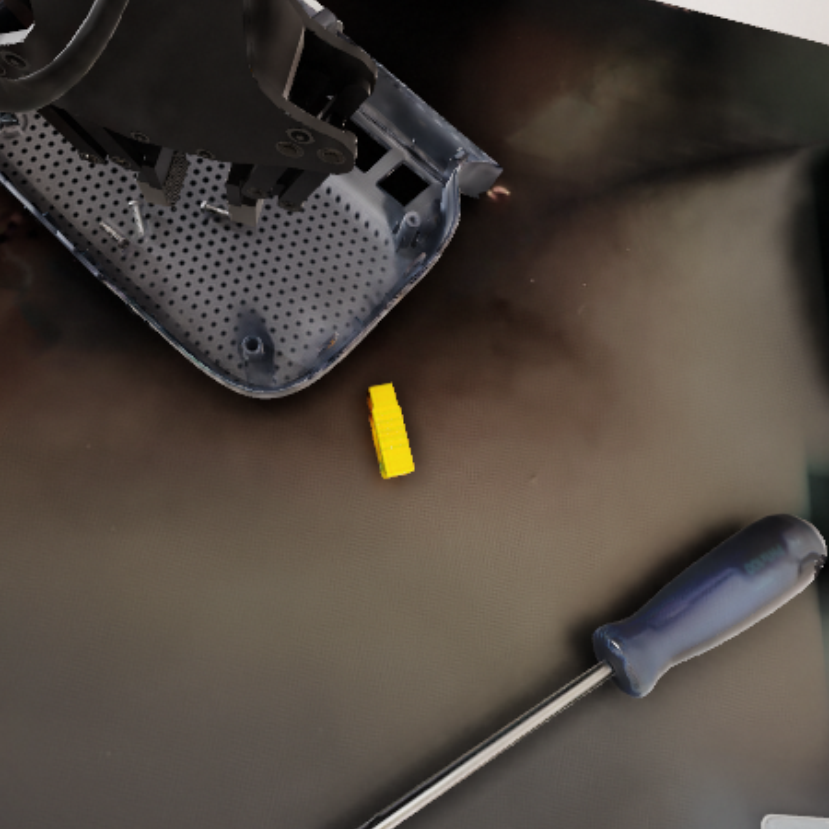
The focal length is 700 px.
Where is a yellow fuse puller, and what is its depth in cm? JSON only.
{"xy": [385, 422], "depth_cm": 23.6}
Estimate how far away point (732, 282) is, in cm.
28.9
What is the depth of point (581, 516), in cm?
24.5
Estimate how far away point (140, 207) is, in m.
0.248
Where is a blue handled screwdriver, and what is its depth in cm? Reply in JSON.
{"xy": [785, 542], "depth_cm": 23.0}
